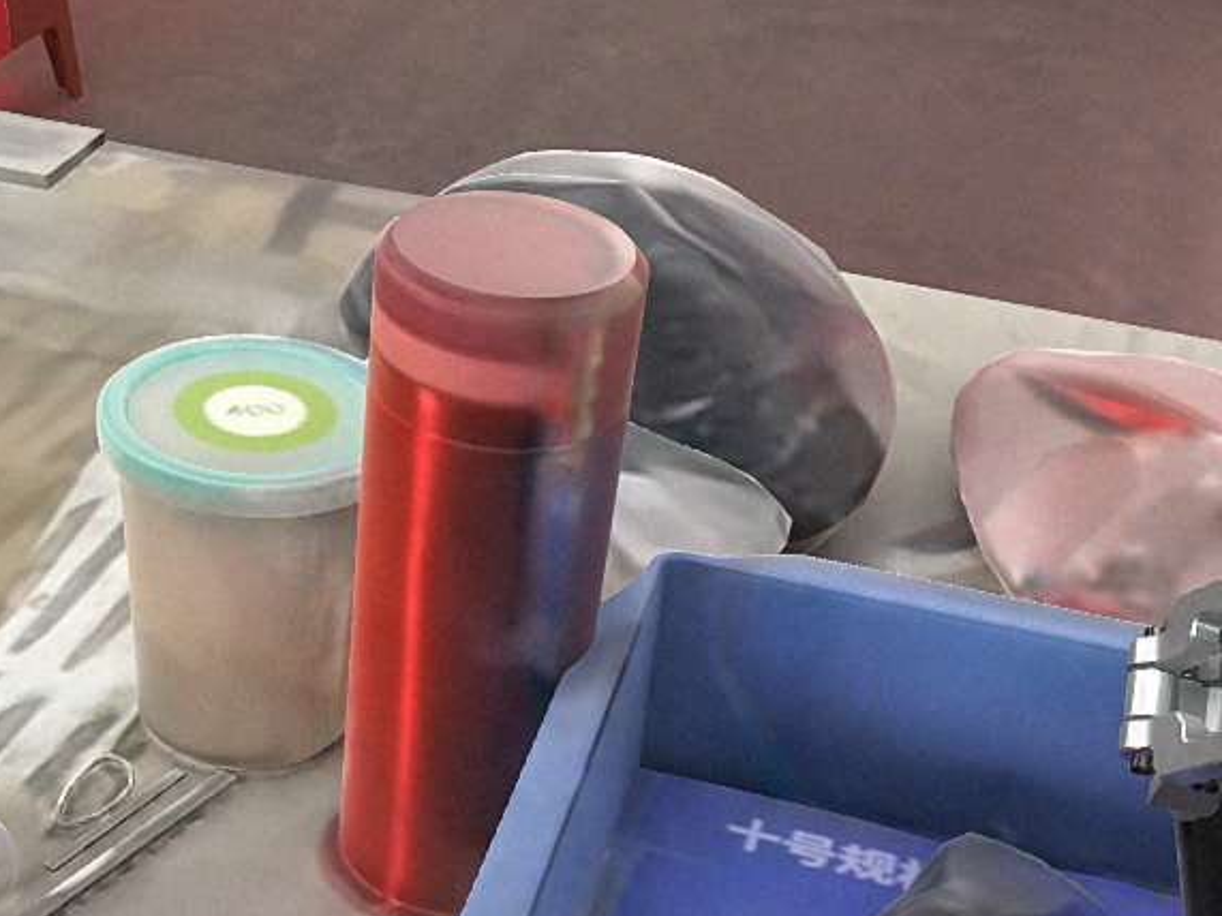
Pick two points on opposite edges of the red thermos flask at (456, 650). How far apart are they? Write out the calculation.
Actual size ≈ 5.8 cm
Edges: (351, 639), (573, 664)
Size in pixels = √((573 - 351)² + (664 - 639)²) = 223 px
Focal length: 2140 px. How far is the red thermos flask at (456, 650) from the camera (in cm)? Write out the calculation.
Distance from the camera = focal length · actual size / size in pixels = 2140 · 5.8 / 223 = 55.7 cm
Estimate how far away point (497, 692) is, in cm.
53.3
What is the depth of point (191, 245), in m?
0.88
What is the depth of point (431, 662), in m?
0.53
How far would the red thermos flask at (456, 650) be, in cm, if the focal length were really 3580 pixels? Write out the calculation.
Distance from the camera = focal length · actual size / size in pixels = 3580 · 5.8 / 223 = 93.1 cm
